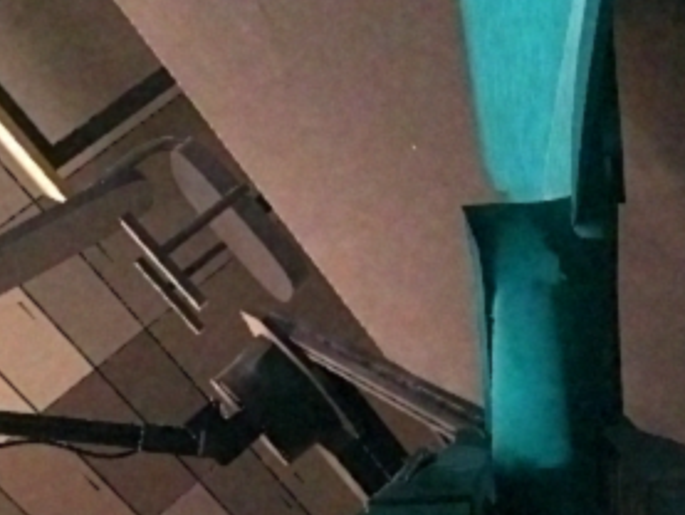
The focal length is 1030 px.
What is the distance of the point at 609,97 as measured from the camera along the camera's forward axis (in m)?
0.171

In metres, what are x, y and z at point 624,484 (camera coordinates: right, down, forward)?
(0.034, 0.027, 0.120)

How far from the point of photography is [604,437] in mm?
134

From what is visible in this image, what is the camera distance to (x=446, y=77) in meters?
0.322

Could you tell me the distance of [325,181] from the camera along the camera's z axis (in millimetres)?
521

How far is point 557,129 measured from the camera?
16.8cm

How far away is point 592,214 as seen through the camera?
0.452 ft

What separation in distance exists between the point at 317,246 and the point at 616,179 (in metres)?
0.469

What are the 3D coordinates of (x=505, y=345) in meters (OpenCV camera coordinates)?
(0.021, 0.011, 0.131)

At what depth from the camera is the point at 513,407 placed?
5.01 inches

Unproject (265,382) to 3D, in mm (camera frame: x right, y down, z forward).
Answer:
(-62, 105, 879)

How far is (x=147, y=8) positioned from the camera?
57.1cm

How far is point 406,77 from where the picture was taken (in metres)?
0.348
